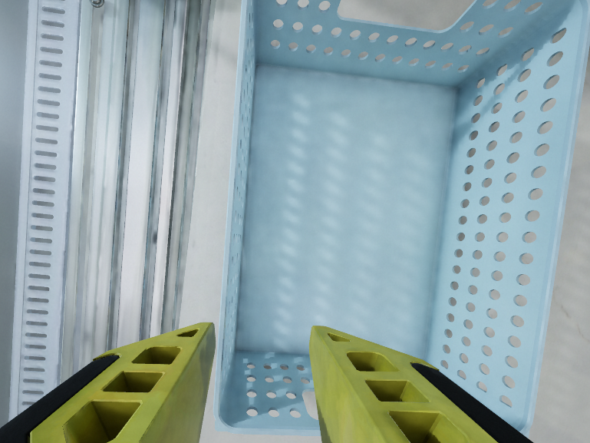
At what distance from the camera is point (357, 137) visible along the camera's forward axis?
9.66 inches

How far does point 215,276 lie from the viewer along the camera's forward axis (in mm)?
207

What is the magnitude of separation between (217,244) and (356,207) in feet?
0.45

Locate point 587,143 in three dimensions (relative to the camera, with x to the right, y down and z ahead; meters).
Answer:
(0.286, -0.070, 0.305)

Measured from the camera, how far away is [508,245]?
20.1cm

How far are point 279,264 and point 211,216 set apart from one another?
0.260 ft

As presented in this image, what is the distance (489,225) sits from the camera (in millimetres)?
216

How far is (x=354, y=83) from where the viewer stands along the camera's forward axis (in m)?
0.25

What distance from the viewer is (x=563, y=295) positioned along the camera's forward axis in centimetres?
28.9

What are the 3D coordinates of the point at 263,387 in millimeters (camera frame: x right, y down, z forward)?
(-27, 130, 162)

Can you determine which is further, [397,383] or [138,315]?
[138,315]

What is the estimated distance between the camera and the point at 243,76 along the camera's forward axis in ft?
0.47

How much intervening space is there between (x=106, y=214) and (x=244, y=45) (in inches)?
6.91

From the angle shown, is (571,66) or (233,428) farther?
(571,66)

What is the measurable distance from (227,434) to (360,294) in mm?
194

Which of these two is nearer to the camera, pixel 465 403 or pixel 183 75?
pixel 465 403

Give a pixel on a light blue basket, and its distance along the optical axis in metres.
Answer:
[386, 154], 0.251 metres

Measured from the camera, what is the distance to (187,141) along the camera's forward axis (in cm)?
21.6
